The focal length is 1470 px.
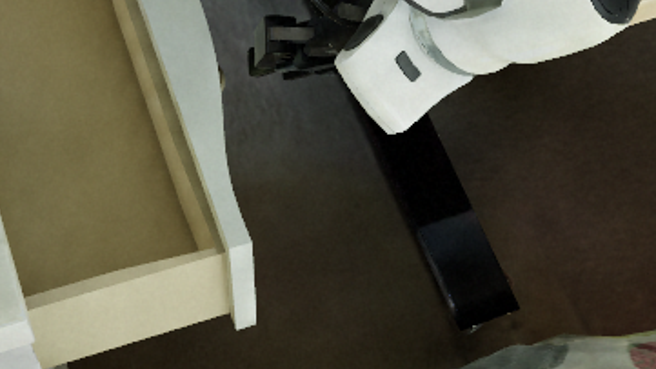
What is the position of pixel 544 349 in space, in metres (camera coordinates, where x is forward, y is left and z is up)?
(1.351, -0.200, -0.153)

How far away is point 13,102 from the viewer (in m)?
1.224

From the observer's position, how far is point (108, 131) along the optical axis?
1215 mm

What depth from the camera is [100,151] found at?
1207mm

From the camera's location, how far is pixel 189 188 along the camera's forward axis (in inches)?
42.79

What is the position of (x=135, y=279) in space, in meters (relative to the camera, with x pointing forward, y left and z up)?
(1.040, 0.134, -0.066)

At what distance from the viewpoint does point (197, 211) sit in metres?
1.093

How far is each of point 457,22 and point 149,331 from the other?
0.376 meters

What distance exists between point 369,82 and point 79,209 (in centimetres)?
34.6

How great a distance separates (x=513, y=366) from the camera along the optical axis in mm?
1327

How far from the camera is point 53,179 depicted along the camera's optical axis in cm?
119.5

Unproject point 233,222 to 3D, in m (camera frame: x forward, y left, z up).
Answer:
(1.029, 0.065, -0.027)

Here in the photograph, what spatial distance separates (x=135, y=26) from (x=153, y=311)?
0.707 ft

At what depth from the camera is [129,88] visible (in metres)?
1.234

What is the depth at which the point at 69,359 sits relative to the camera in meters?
1.129
